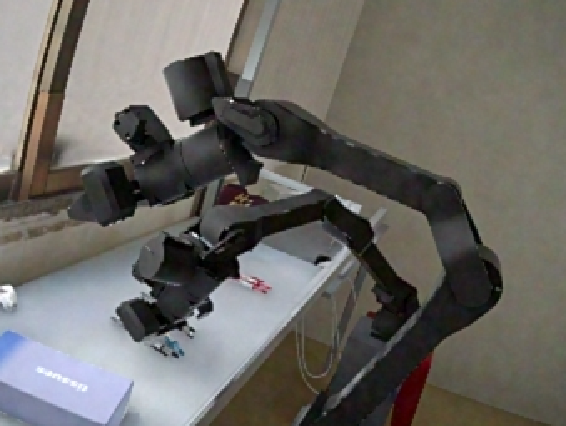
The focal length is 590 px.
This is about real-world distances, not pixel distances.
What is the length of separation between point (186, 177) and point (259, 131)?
0.345ft

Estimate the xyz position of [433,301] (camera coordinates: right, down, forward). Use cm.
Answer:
(14.1, 8.5, 54.2)

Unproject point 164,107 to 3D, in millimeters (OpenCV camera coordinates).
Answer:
(-290, -251, 1402)

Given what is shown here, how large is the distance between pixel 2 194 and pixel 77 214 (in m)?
0.45

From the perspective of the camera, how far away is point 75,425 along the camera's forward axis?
2.133ft

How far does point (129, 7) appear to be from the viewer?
43.12 inches

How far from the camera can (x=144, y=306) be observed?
85.0cm

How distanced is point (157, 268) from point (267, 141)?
0.30 meters

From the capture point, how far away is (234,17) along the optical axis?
156.2 centimetres

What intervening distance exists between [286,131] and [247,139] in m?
0.04

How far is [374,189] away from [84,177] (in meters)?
0.29

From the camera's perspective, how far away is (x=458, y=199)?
0.53 meters

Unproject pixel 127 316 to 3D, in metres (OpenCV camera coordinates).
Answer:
(-0.224, 0.149, 0.826)

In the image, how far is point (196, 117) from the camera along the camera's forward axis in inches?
23.95

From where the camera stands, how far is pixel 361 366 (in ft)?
3.94

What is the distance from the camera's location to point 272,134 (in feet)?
1.85

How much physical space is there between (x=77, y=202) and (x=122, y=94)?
2.071ft

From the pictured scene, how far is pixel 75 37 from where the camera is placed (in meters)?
0.97
